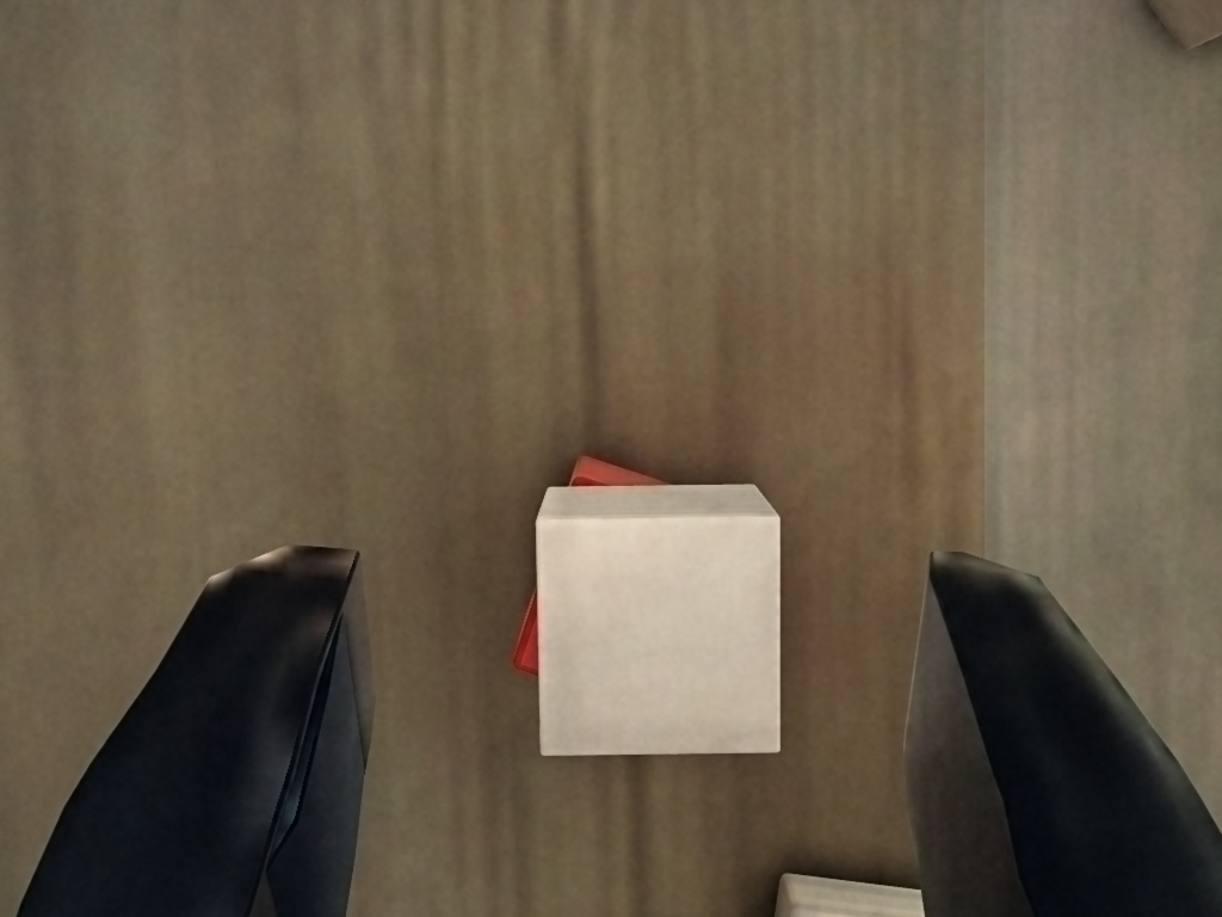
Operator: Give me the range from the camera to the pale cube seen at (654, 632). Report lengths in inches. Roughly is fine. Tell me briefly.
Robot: From the lens, the pale cube seen at (654, 632) is about 6in away.
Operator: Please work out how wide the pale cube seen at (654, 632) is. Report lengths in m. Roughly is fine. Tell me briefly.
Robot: Width-wise, the pale cube seen at (654, 632) comes in at 0.03m.
